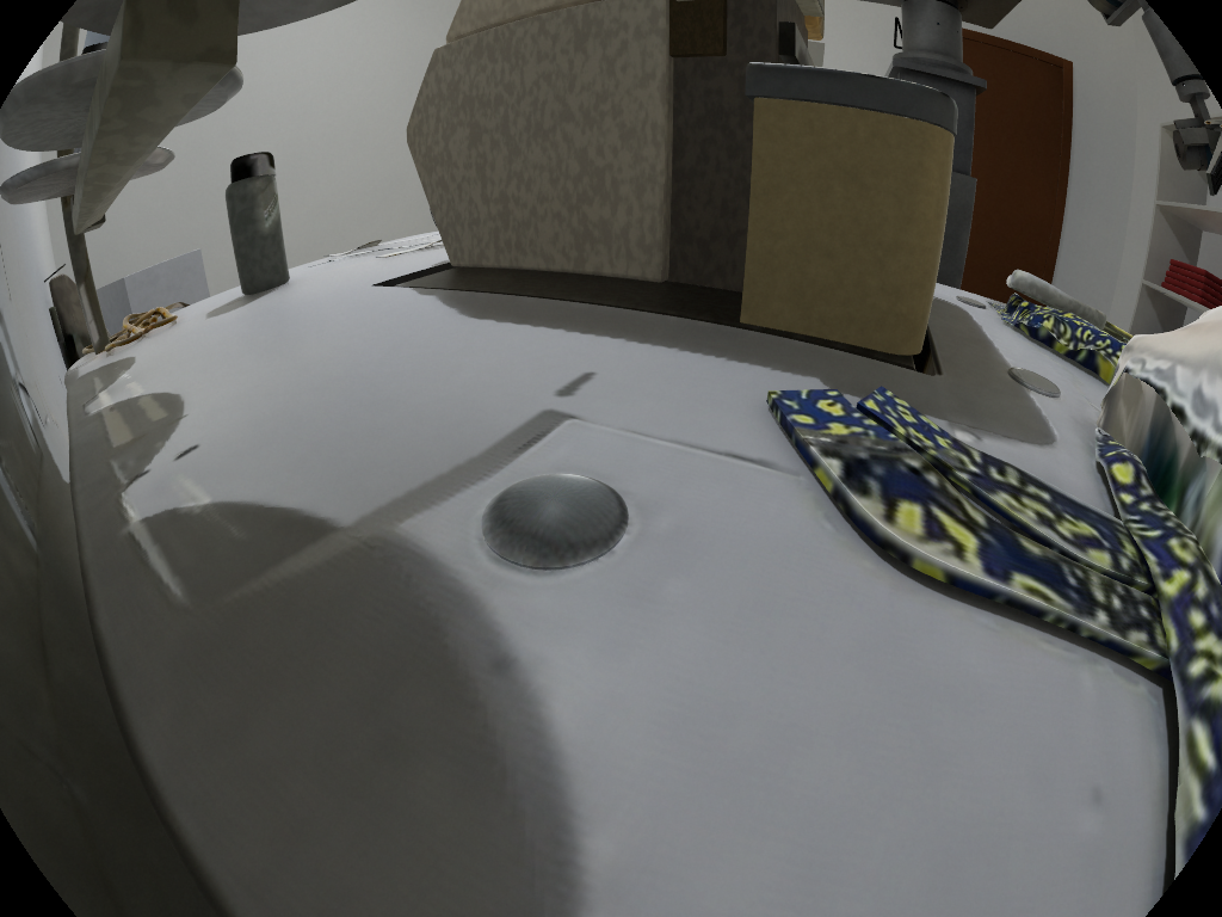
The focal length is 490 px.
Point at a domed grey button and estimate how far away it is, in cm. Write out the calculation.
Position in the image: (545, 508)
Edges: (481, 527), (628, 516)
Apparent size = sqrt((628 - 481)^2 + (527 - 516)^2) = 147 px
Physical size ≈ 2.4 cm
Distance from the camera = focal length * physical size / apparent size = 490 * 2.4 / 147 = 8.0 cm
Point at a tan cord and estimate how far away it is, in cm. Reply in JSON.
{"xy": [124, 340], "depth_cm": 22.3}
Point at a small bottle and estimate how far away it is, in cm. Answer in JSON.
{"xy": [261, 227], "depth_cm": 28.3}
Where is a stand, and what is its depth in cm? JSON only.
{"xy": [205, 86], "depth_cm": 6.0}
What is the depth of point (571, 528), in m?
0.074
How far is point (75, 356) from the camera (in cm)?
50.2
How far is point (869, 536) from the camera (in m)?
0.073
